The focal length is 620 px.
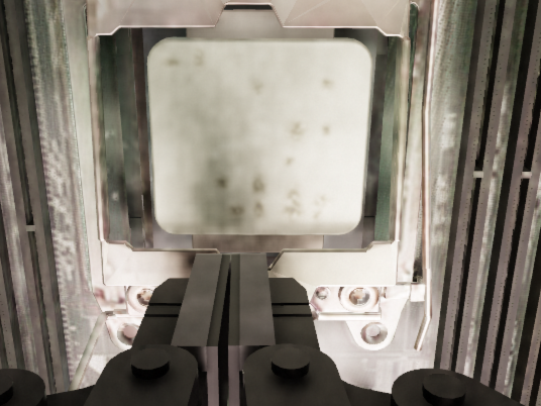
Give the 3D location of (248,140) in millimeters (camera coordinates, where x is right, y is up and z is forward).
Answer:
(-4, 12, 121)

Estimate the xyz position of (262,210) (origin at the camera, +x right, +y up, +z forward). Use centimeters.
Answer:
(-0.2, -0.2, 12.6)

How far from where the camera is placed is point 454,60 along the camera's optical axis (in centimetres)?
12.5

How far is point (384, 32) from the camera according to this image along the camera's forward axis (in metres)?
0.114

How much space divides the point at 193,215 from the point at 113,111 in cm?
2.7

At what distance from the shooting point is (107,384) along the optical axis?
0.245ft

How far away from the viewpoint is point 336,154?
0.401ft

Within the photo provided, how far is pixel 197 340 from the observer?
8.7 cm

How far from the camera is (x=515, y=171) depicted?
0.129 metres

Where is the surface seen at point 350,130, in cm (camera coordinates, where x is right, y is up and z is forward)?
(1.6, 1.4, 12.1)

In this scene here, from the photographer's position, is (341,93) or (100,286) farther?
(100,286)

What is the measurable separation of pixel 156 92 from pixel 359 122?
0.130 ft

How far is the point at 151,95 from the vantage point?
11.7 cm

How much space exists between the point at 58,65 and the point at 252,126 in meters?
0.041

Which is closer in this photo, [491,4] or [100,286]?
[491,4]

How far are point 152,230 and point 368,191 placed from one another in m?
0.047

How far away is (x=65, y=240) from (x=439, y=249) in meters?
0.084

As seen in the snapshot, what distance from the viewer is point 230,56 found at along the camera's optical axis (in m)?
0.115

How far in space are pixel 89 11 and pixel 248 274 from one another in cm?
5.6

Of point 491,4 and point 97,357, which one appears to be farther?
point 97,357

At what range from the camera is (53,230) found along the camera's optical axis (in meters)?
0.135
